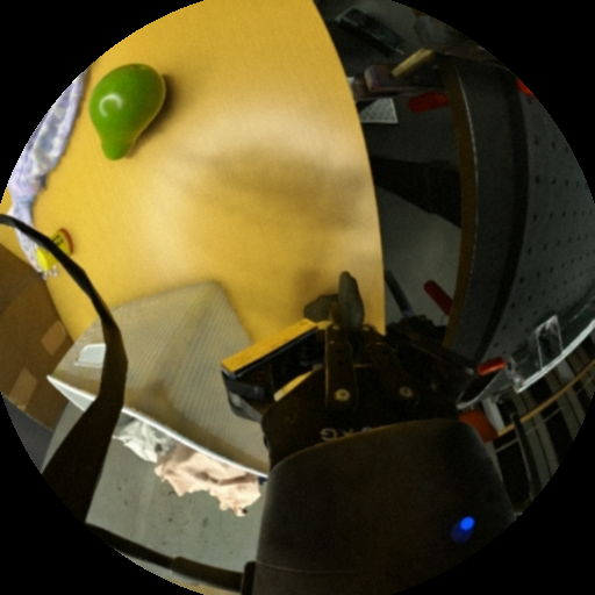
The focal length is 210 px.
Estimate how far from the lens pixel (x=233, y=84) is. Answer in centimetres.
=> Close to 10.7 cm.
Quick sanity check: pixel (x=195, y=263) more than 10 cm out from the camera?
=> yes
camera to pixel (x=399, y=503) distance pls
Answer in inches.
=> Depth: 0.9 in.
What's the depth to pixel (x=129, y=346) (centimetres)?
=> Roughly 14.9 cm from the viewpoint.
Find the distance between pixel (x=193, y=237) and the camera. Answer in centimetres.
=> Looks like 19.4 cm.
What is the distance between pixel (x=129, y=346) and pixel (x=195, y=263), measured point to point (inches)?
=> About 4.4 in.
